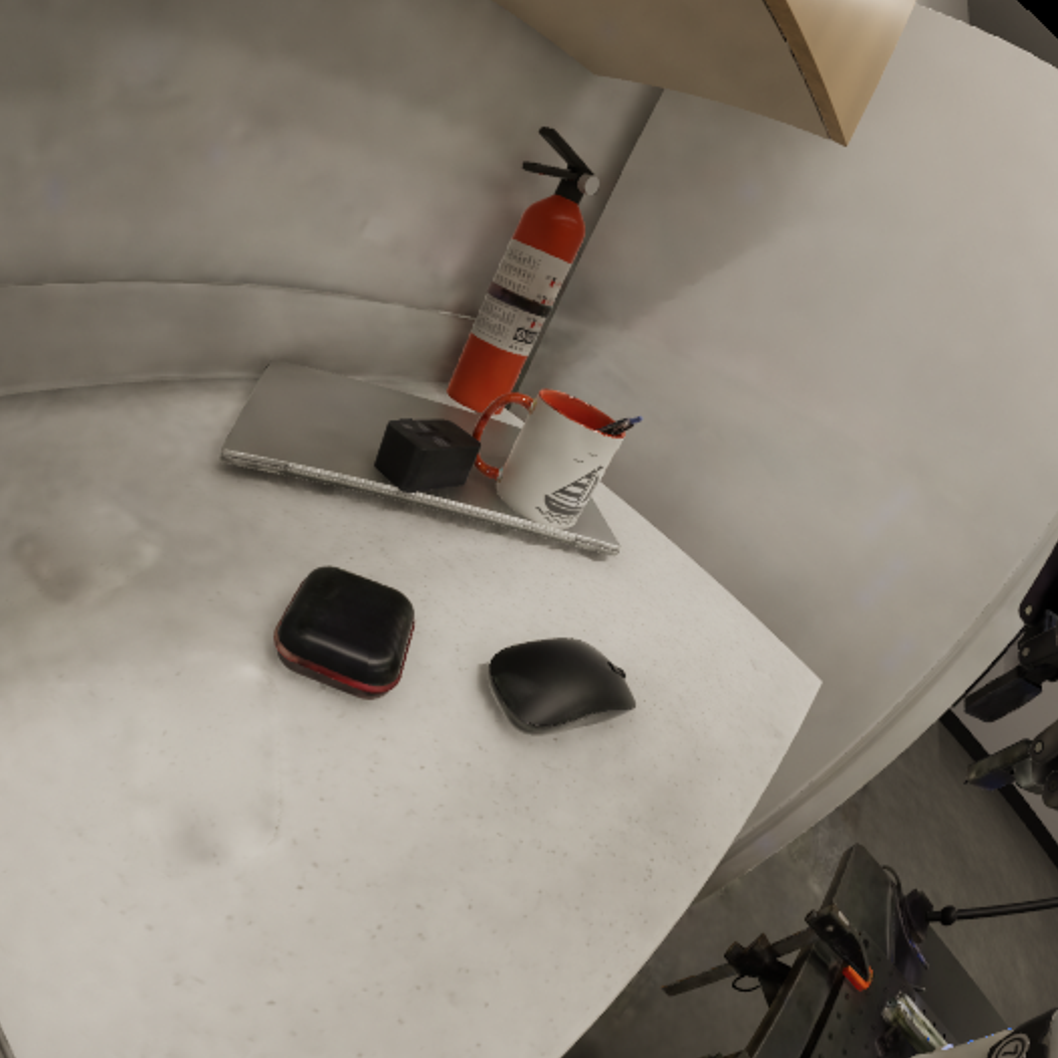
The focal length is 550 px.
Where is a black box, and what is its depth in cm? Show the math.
Pixel: (437, 439)
Edges: (376, 455), (476, 455)
Span in pixels = 476 - 376 = 100 px
Physical span ≈ 8.3 cm
Distance = focal length × physical span / span in pixels = 550 × 8.3 / 100 = 45.6 cm
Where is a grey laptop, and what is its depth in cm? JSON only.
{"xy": [344, 425], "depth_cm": 47.5}
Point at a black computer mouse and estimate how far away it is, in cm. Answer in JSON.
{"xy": [560, 670], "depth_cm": 32.0}
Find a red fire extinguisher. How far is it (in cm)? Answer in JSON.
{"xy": [548, 226], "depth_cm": 54.4}
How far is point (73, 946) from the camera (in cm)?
13.7
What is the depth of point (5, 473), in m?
0.286
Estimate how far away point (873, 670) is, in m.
0.540
